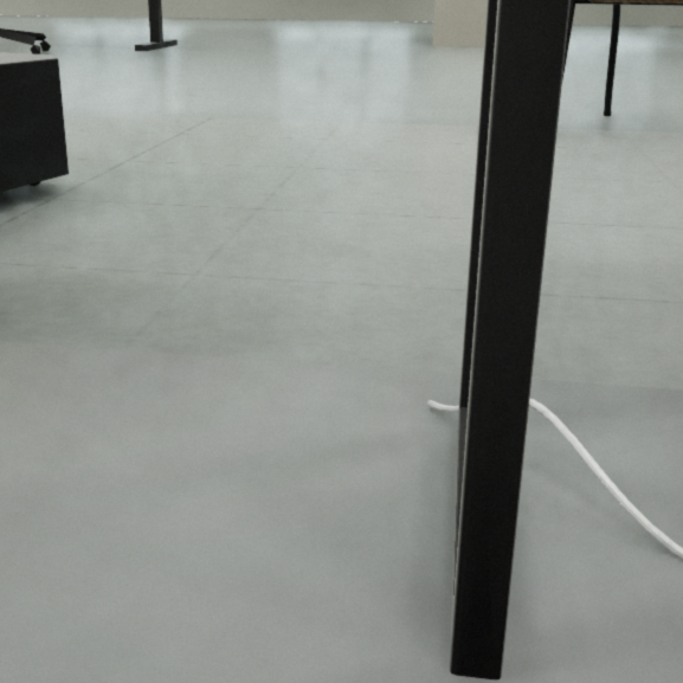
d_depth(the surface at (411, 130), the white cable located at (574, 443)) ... 70.7 in
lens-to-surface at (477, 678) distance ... 20.7 in
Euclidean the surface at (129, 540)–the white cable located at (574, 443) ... 13.5 in
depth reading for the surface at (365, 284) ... 47.7 in
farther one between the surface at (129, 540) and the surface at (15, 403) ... The surface at (15, 403)
